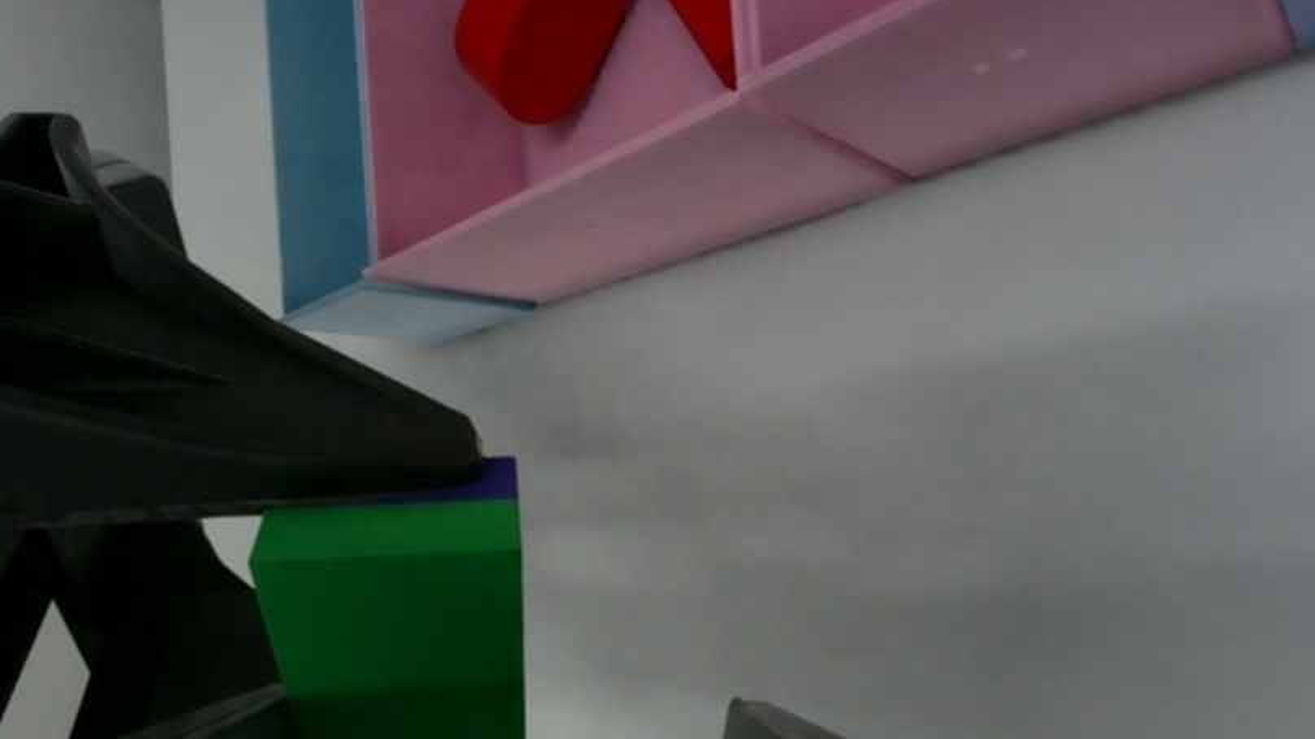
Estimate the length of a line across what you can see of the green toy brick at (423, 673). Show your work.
True span ≈ 3.2 cm
Opposite edges: (281, 680), (523, 669)
Span in the image = √((523 − 281)² + (680 − 669)²) = 242 px
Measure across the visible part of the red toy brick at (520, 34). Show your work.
True span ≈ 5.6 cm
Opposite edges: (454, 34), (618, 34)
Span in the image = 618 − 454 = 164 px
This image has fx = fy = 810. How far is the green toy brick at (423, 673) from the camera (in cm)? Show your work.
Distance from the camera = focal length × true span / span in the image = 810 × 3.2 / 242 = 10.7 cm
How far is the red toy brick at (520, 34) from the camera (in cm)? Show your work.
Distance from the camera = focal length × true span / span in the image = 810 × 5.6 / 164 = 27.7 cm
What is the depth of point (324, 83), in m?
0.344
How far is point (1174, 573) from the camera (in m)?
0.172
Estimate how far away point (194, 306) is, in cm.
12.8
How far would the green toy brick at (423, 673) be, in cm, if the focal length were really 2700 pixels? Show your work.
Distance from the camera = focal length × true span / span in the image = 2700 × 3.2 / 242 = 35.7 cm
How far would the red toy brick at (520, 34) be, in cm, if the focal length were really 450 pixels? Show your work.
Distance from the camera = focal length × true span / span in the image = 450 × 5.6 / 164 = 15.4 cm
